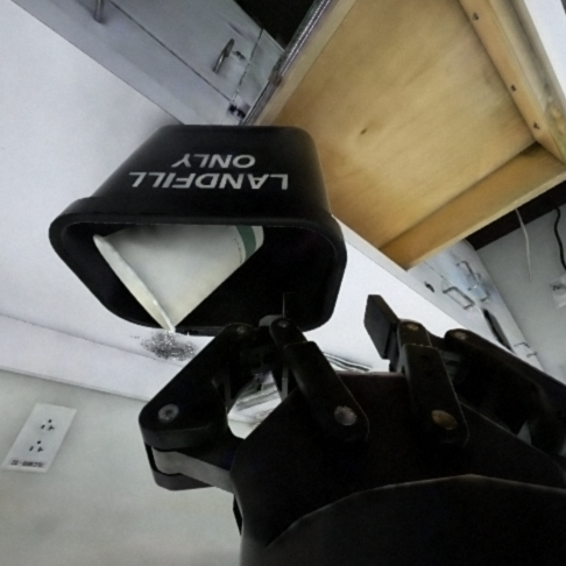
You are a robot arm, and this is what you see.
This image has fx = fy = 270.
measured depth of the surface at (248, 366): 11.7 cm
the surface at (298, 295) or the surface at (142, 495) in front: The surface at (298, 295)
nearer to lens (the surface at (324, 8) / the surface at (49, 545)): The surface at (324, 8)
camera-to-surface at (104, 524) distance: 51.3 cm
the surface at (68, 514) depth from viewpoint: 49.1 cm
